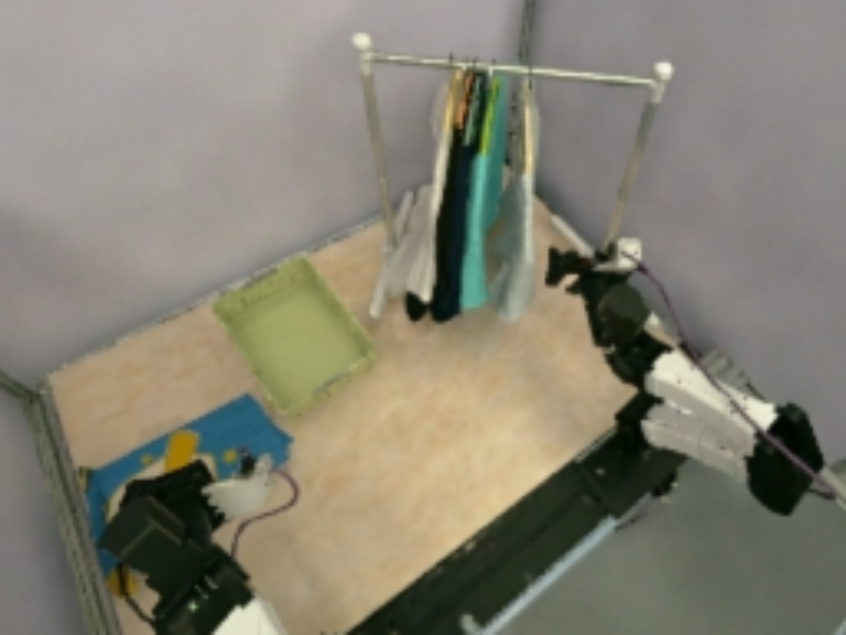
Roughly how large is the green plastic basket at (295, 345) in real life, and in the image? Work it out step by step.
Real size: about 22.6 cm
Edges: (248, 365), (343, 302)
Size in the image = sqrt((343 - 248)^2 + (365 - 302)^2) = 114 px
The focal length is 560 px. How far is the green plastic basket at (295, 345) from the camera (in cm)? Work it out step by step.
Distance = focal length * real size / size in the image = 560 * 22.6 / 114 = 111.0 cm
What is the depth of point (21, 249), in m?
0.937
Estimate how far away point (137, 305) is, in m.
1.167
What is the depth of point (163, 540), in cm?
57.3
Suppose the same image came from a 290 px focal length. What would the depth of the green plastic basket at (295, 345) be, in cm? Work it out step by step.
Distance = focal length * real size / size in the image = 290 * 22.6 / 114 = 57.5 cm
